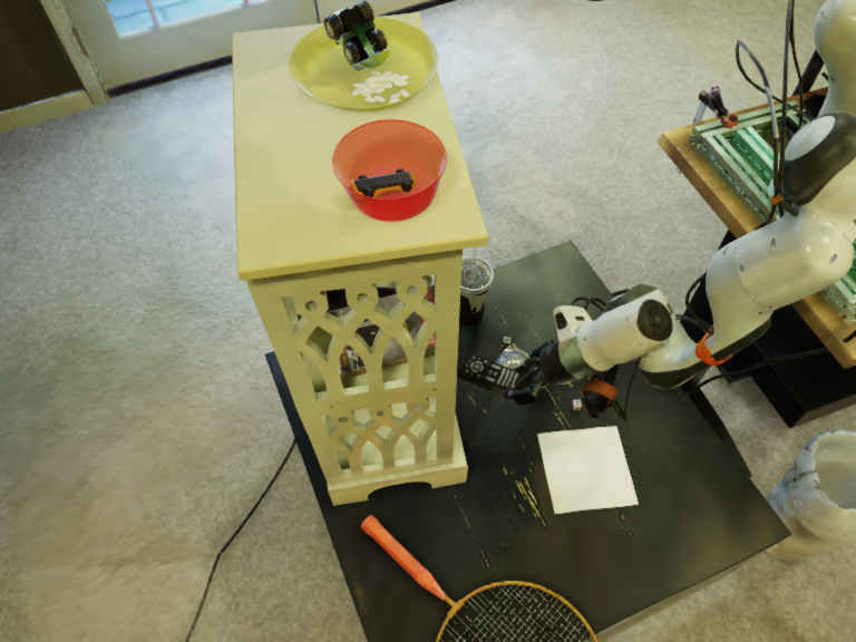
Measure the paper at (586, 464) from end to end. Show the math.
Actual size ≈ 16.5 cm
Opposite edges: (579, 429), (596, 509)
Size in the image = √((596 − 579)² + (509 − 429)²) = 82 px
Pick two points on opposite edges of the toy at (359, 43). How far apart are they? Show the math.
Actual size ≈ 8.1 cm
Opposite edges: (343, 8), (371, 67)
Size in the image = √((371 − 343)² + (67 − 8)²) = 65 px
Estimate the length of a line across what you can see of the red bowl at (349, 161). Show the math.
Actual size ≈ 11.8 cm
Opposite edges: (334, 150), (438, 186)
Size in the image = √((438 − 334)² + (186 − 150)²) = 110 px
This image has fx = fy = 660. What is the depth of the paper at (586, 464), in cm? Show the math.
Depth = focal length × actual size ÷ size in the image = 660 × 16.5 ÷ 82 = 132.8 cm
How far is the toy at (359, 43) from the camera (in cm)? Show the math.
Depth = focal length × actual size ÷ size in the image = 660 × 8.1 ÷ 65 = 82.2 cm
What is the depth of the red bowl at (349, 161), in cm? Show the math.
Depth = focal length × actual size ÷ size in the image = 660 × 11.8 ÷ 110 = 70.8 cm
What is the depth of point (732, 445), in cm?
161.9
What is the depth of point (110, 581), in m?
1.579
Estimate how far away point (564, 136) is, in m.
2.431
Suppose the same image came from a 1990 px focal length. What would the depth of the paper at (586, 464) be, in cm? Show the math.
Depth = focal length × actual size ÷ size in the image = 1990 × 16.5 ÷ 82 = 400.4 cm
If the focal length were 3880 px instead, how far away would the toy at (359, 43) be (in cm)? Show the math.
Depth = focal length × actual size ÷ size in the image = 3880 × 8.1 ÷ 65 = 483.5 cm
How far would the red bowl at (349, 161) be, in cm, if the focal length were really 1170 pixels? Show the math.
Depth = focal length × actual size ÷ size in the image = 1170 × 11.8 ÷ 110 = 125.5 cm
